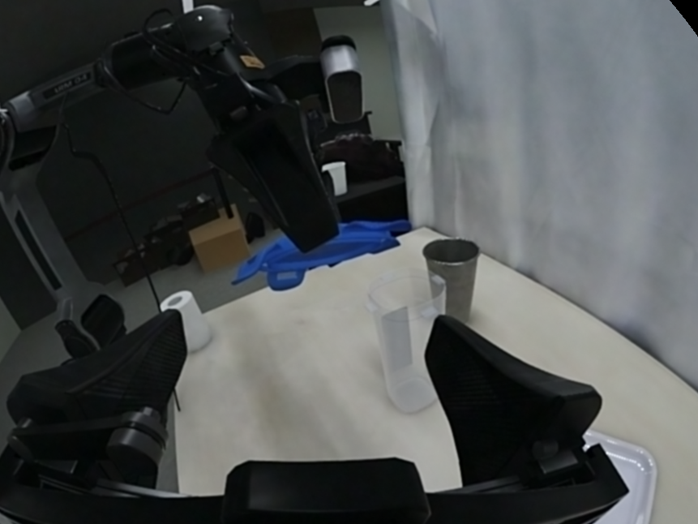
1. how far left-right is the blue lid relative to the hand
[centimetres] Format: JSON Positive means left.
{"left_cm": -2.4}
2. In this picture, pixel column 82, row 280 is left of the gripper or right? Format: JSON
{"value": "left"}
3. how far sideways is pixel column 145, row 44 from the tool tip
[centimetres] Format: JSON Positive means left.
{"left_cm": 13.7}
4. Is the gripper more to the left than pixel column 206, row 437 is? Format: JSON
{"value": false}
5. Would moving the gripper 4 cm in its pointing direction leave it still before the blue lid? Format: JSON
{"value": true}
6. Pixel column 145, row 44 — depth, in centimetres? Format: JSON
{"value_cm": 18.8}
